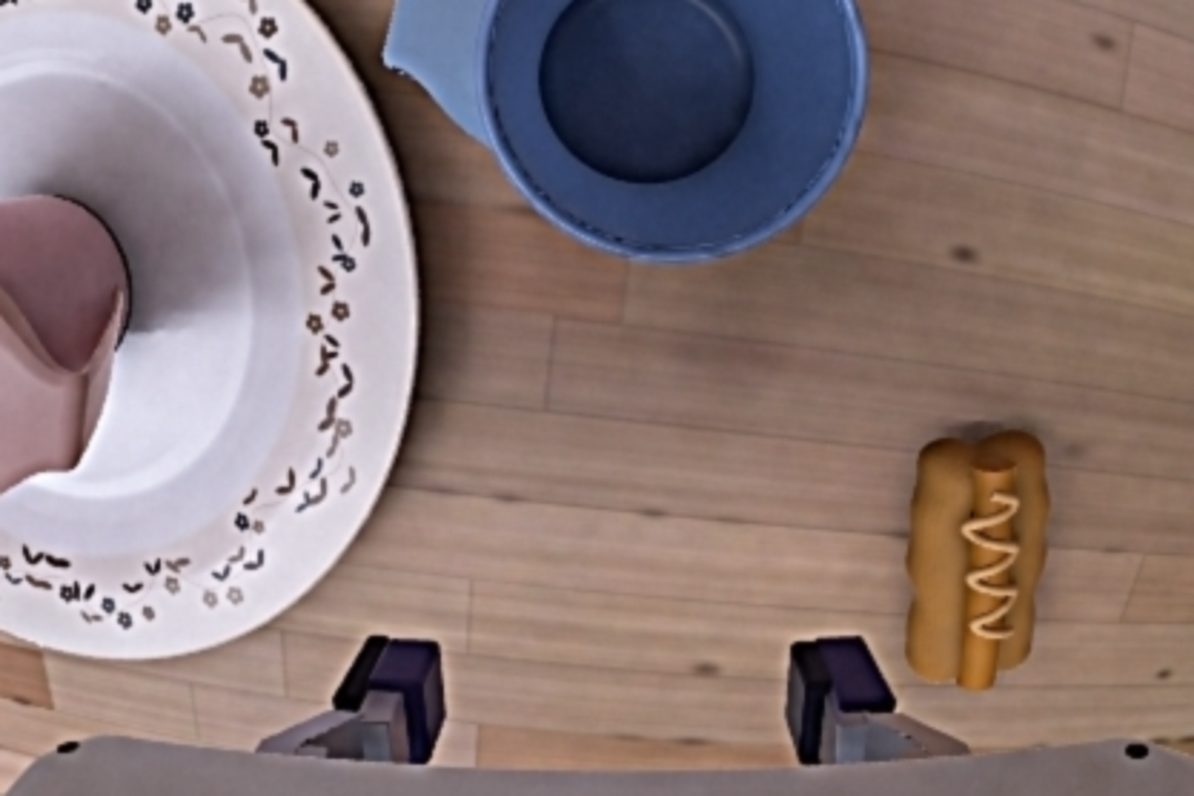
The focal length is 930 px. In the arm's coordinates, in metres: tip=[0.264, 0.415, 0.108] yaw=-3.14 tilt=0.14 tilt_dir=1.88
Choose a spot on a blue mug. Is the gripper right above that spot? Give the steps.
Blue mug: pixel (728, 70)
Spot straight below the gripper: (605, 477)
Offset right in the image ≈ 0.037 m
Offset up in the image ≈ 0.134 m
Image right, in the arm's axes = (cos(yaw), sin(yaw)) = (cos(-3.14), sin(-3.14)) = (-1.000, -0.002)
Image up, in the arm's axes = (-sin(yaw), cos(yaw)) = (0.002, -1.000)
Move = offset right · image right + offset up · image up = 0.037 · (-1.000, -0.002) + 0.134 · (0.002, -1.000) = (-0.037, -0.134) m
New position = tip + move = (0.264, 0.415) + (-0.037, -0.134) = (0.227, 0.281) m
Distance to move = √((-0.037)² + (-0.134)²) = 0.139 m
Lined up (within 0.02 m)? 0.139 ≥ 0.02, so no
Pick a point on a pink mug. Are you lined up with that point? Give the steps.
Pink mug: pixel (38, 302)
Spot straight below the gripper: (605, 477)
Offset right in the image ≈ -0.155 m
Offset up in the image ≈ 0.082 m
Image right, in the arm's axes = (cos(yaw), sin(yaw)) = (cos(-3.14), sin(-3.14)) = (-1.000, -0.002)
Image up, in the arm's axes = (-sin(yaw), cos(yaw)) = (0.002, -1.000)
Move = offset right · image right + offset up · image up = -0.155 · (-1.000, -0.002) + 0.082 · (0.002, -1.000) = (0.155, -0.082) m
New position = tip + move = (0.264, 0.415) + (0.155, -0.082) = (0.419, 0.333) m
Distance to move = √(0.155² + (-0.082)²) = 0.175 m
Lined up (within 0.02 m)? 0.175 ≥ 0.02, so no
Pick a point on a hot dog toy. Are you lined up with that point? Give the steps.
Hot dog toy: pixel (980, 554)
Spot straight below the gripper: (605, 477)
Offset right in the image ≈ 0.129 m
Offset up in the image ≈ -0.021 m
Image right, in the arm's axes = (cos(yaw), sin(yaw)) = (cos(-3.14), sin(-3.14)) = (-1.000, -0.002)
Image up, in the arm's axes = (-sin(yaw), cos(yaw)) = (0.002, -1.000)
Move = offset right · image right + offset up · image up = 0.129 · (-1.000, -0.002) + (-0.021) · (0.002, -1.000) = (-0.129, 0.021) m
New position = tip + move = (0.264, 0.415) + (-0.129, 0.021) = (0.135, 0.436) m
Distance to move = √((-0.129)² + 0.021²) = 0.131 m
Lined up (within 0.02 m)? 0.131 ≥ 0.02, so no
